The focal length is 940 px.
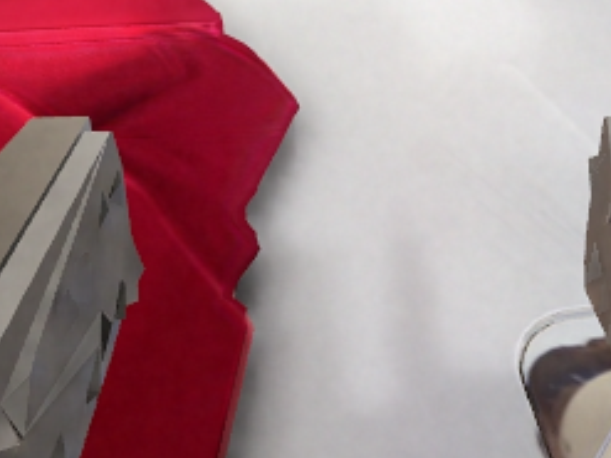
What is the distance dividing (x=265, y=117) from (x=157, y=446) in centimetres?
8.9

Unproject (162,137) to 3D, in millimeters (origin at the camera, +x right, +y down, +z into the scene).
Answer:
(-32, -20, 209)

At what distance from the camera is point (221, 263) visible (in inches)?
7.31

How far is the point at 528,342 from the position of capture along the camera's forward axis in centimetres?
18.5

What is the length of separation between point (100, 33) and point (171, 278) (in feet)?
0.277

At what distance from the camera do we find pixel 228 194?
200 mm

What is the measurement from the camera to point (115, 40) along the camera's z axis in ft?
0.766

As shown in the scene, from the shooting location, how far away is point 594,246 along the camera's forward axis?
7.1 cm

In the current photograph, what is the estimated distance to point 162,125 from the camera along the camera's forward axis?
212 mm

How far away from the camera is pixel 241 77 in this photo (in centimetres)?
22.6

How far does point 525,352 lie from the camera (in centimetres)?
18.3

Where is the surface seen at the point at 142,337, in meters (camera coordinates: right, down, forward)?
(-0.029, 0.020, 0.169)

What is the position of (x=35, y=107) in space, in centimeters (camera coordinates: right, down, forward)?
(-6.1, -2.7, 21.2)

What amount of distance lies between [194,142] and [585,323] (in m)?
0.092

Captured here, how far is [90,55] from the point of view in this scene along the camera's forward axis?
0.228 metres
